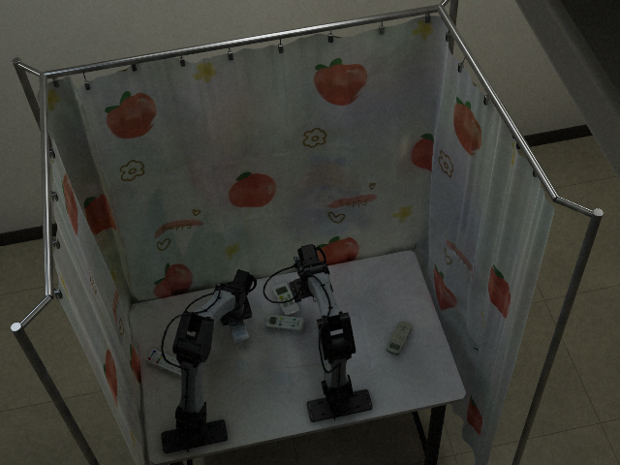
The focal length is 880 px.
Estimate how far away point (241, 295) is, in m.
2.68
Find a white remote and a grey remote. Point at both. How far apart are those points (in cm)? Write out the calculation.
White remote: at (298, 326), depth ≈ 293.1 cm
Grey remote: at (392, 345), depth ≈ 287.6 cm
Offset in the image plane ≈ 31.2 cm
Depth offset = 293.1 − 287.6 = 5.5 cm
Distance = √(offset in the image plane² + depth offset²) = √(31.2² + 5.5²) = 31.7 cm
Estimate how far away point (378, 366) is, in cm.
284.8
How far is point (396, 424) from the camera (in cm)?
352.2
